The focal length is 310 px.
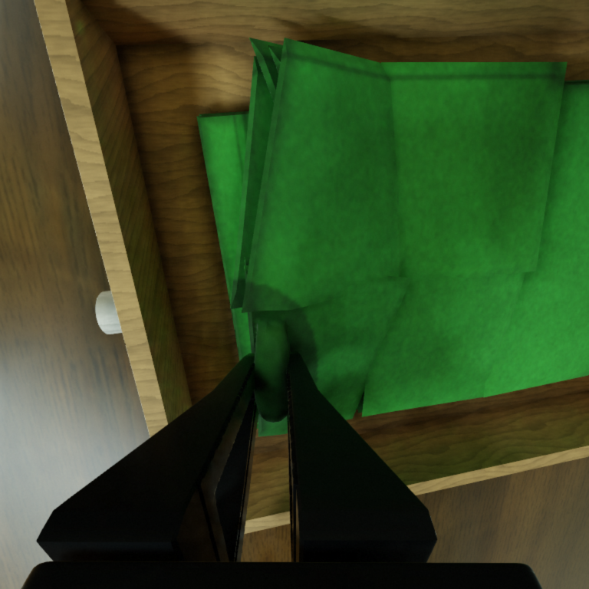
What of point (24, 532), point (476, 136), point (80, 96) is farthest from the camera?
point (24, 532)

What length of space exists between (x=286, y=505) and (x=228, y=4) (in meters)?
0.203

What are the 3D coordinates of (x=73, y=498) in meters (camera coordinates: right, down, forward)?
(-0.036, 0.033, 0.050)

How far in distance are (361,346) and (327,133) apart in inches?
3.48

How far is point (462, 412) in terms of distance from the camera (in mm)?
197

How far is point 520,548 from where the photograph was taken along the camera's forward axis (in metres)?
0.251

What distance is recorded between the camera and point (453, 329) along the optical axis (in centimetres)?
15.3

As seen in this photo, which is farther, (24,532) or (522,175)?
(24,532)

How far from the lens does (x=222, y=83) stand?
5.08 inches

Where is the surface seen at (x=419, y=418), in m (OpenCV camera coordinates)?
(0.078, 0.077, 0.193)

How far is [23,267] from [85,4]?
0.106m

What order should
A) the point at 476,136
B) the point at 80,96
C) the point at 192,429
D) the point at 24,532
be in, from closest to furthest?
the point at 192,429 < the point at 80,96 < the point at 476,136 < the point at 24,532

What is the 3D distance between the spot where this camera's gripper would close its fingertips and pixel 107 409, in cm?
10.5

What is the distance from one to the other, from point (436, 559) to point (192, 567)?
0.286m

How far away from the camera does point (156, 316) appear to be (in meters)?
0.126

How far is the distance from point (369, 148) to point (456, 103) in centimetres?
4.0

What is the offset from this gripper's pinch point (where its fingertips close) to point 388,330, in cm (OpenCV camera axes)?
(5.2, -1.2, 2.1)

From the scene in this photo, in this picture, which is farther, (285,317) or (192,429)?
(285,317)

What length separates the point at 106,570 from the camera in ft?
0.137

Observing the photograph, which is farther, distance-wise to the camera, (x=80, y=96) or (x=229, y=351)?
(x=229, y=351)

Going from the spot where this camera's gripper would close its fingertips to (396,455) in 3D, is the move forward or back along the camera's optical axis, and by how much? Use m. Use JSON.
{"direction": "forward", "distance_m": 0.047}

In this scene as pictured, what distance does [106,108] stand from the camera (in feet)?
0.341

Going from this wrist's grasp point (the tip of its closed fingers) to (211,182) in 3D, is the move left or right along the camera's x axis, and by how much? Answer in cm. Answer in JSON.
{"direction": "left", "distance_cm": 2.7}

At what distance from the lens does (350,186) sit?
0.115 metres

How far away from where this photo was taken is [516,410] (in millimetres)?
197

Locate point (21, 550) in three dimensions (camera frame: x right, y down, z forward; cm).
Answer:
(-15.8, 14.8, 17.9)

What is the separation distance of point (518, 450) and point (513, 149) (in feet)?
0.500
